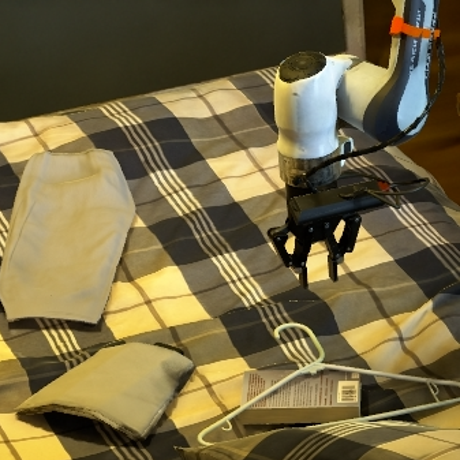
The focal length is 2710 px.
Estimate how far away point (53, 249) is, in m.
4.385
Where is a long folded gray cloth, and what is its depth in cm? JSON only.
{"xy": [63, 239], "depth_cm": 440.5}
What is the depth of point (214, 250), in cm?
437.0
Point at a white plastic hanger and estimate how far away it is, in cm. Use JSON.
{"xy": [306, 370], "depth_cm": 395.6}
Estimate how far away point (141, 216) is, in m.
4.496
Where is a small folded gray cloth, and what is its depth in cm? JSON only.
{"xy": [131, 396], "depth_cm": 394.5}
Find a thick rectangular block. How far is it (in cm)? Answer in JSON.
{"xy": [298, 397], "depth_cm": 391.2}
